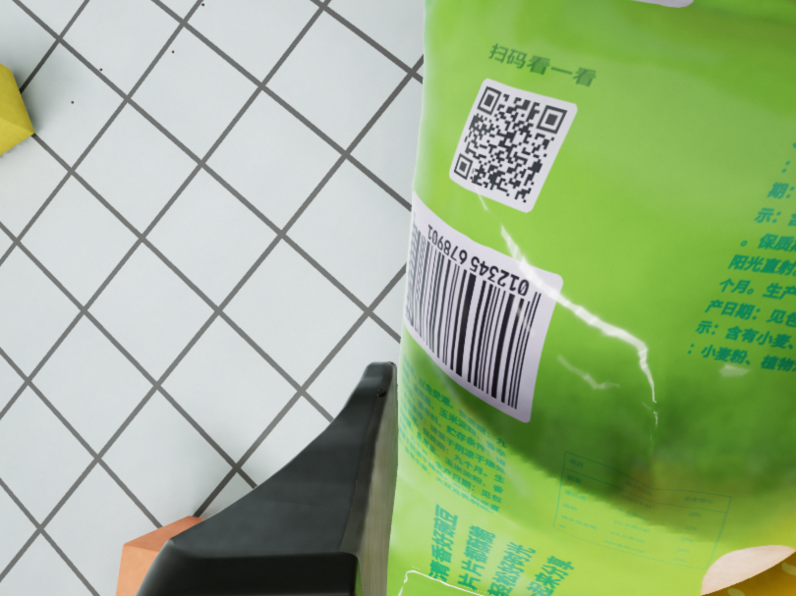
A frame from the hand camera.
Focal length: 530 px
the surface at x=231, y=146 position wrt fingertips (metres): 0.120 left, 0.035 up, 0.125 forward
